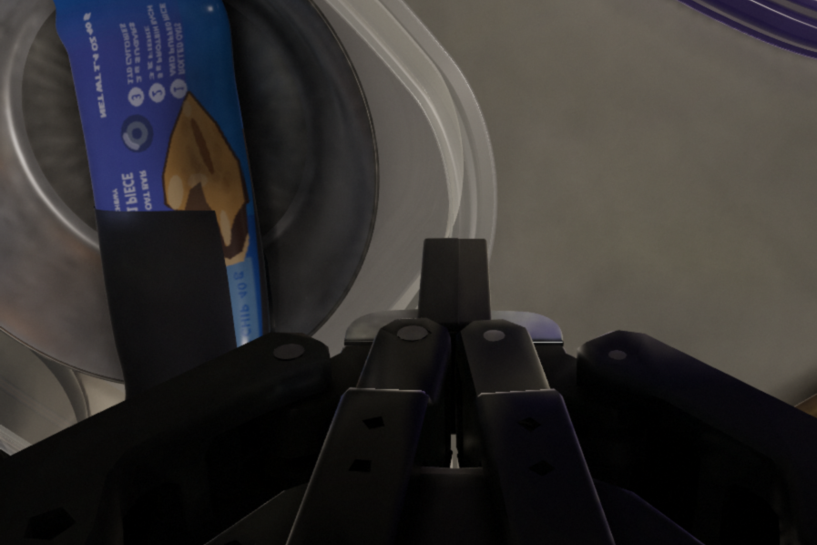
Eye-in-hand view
- Operator question: how far should I jog the arm left/right and up/down to center on the blue packet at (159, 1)?
- left by 76 mm, up by 41 mm
- If I want the fingers aimed exactly at the point at (345, 134), how do I shift them without going forward?
- left by 29 mm, up by 10 mm
- How far forward is the blue packet, measured from the fingertips along where the gripper points?
- around 78 mm
- from the fingertips, is the point at (718, 318) under 86 mm away
- no
